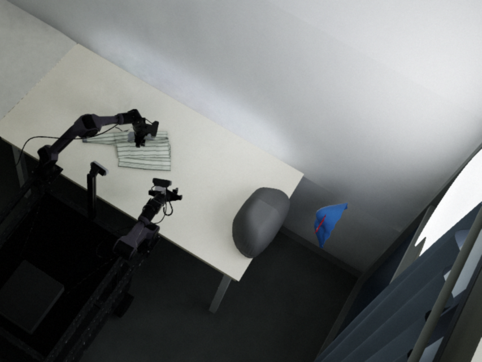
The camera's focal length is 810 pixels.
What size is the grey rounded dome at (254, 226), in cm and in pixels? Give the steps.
True size ≈ 37.9 cm
Opposite edges: (238, 250), (279, 189)
Size in pixels = √((279 - 238)² + (250 - 189)²) = 73 px
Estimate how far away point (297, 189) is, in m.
4.416
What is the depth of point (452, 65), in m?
3.045
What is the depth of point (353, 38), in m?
3.220
